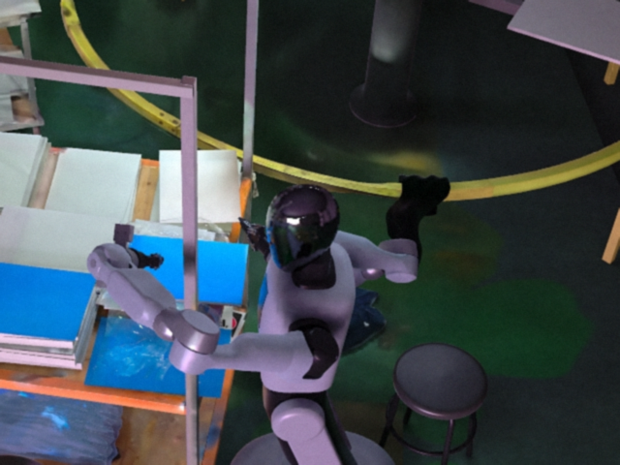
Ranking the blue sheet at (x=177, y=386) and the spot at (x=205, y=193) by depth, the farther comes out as the spot at (x=205, y=193).
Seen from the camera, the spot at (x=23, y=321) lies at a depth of 3.2 m.
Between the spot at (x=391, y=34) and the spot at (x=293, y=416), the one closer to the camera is the spot at (x=293, y=416).
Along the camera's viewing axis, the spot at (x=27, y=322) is 3.2 m out.
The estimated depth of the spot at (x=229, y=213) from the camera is 3.7 m.
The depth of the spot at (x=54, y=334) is 3.1 m.
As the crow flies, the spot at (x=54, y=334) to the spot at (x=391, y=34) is 2.5 m.
